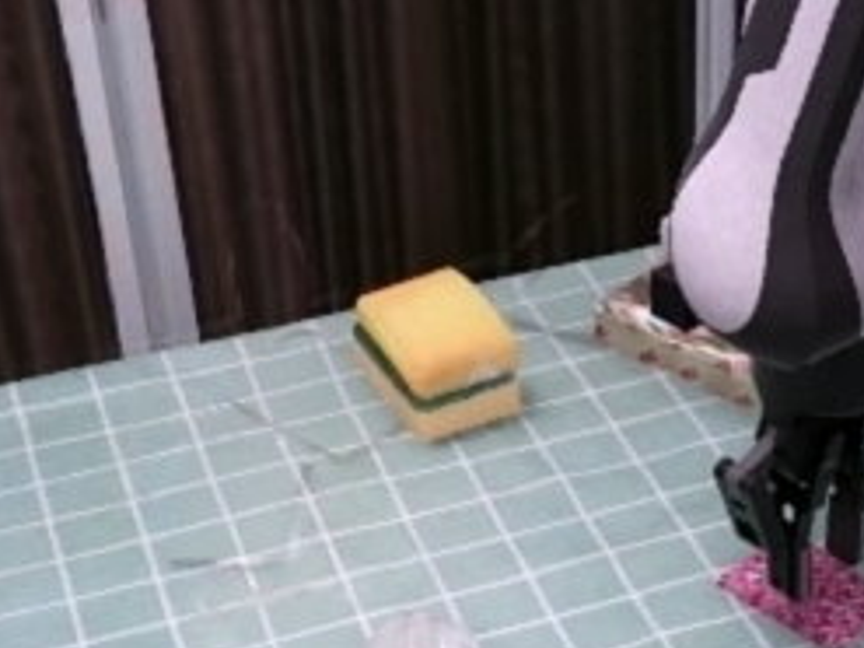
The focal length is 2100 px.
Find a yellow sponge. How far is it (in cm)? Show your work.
Position in the image: (445, 355)
Endpoints: (381, 352), (495, 314)
Span in the image = sqrt((495 - 381)^2 + (352 - 314)^2) = 120 px
True span: about 7.3 cm
Depth = focal length * true span / span in the image = 2100 * 7.3 / 120 = 127.8 cm
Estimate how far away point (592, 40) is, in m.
1.586
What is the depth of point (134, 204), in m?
1.381
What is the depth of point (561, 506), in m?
1.201
